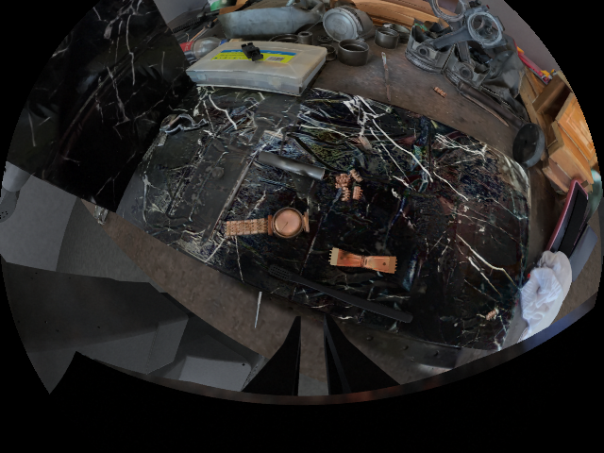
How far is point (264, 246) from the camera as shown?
262mm

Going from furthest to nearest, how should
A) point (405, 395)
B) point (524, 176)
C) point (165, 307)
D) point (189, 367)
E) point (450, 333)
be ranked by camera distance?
point (189, 367) → point (165, 307) → point (524, 176) → point (450, 333) → point (405, 395)

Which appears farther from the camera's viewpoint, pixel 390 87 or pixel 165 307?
pixel 165 307

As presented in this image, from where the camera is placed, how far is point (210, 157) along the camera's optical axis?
0.304m

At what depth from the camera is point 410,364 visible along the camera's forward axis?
0.210 metres

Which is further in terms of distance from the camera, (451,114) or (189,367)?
(189,367)

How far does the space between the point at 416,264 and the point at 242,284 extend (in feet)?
0.746

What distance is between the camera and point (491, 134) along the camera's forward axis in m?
0.281

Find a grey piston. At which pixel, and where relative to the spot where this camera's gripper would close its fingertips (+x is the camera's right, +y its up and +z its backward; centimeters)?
(342, 24), offset (8.7, 53.5, -18.7)

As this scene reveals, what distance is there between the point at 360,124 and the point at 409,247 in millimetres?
202

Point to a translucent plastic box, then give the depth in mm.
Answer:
(227, 59), 301 mm

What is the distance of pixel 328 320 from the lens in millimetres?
115

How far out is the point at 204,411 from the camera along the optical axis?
0.057ft

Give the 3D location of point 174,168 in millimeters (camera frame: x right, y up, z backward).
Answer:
(-223, 101, -307)

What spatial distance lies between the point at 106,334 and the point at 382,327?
38.6 centimetres

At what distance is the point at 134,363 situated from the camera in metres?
0.232

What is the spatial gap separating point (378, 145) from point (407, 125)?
0.071m

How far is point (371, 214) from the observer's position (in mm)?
261

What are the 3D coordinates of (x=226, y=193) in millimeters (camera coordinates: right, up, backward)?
(-109, 47, -285)

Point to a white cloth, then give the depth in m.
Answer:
(530, 285), 0.189 m
